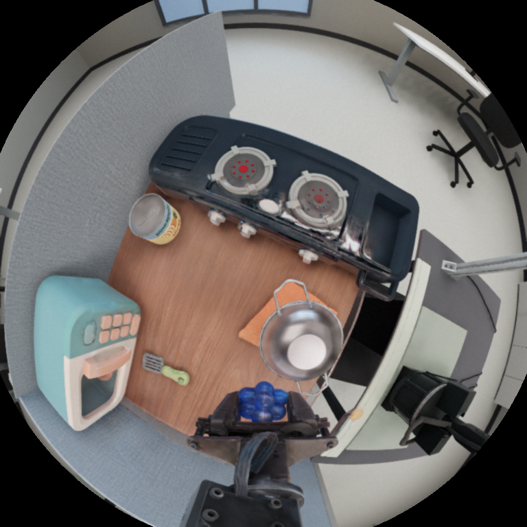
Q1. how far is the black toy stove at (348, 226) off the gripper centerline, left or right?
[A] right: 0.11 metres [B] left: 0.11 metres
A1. A

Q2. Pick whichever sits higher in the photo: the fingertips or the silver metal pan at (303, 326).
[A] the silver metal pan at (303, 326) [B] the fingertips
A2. A

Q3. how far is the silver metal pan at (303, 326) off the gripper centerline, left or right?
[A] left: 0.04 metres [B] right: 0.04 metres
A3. B

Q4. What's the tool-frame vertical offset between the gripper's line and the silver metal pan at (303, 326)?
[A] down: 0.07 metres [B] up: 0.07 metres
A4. B

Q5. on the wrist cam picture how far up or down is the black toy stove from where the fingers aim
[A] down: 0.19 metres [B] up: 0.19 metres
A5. B

